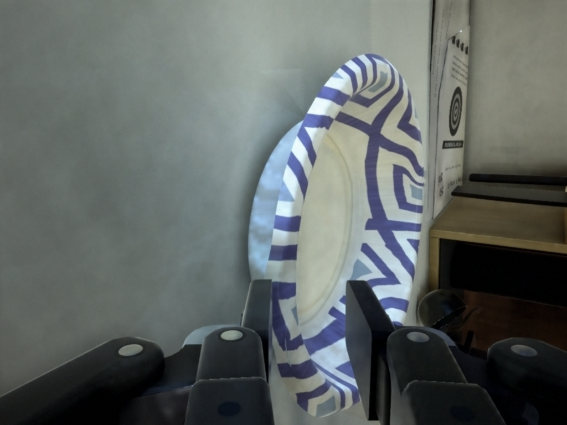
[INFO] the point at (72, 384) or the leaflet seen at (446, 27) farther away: the leaflet seen at (446, 27)
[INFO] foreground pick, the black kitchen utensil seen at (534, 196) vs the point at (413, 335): the point at (413, 335)
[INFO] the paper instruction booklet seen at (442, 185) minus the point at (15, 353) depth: 31 cm
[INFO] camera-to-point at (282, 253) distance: 13 cm
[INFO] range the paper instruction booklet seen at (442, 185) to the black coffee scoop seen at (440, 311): 12 cm
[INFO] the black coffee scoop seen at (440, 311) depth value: 38 cm
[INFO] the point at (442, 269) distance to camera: 42 cm
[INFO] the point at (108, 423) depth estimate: 8 cm
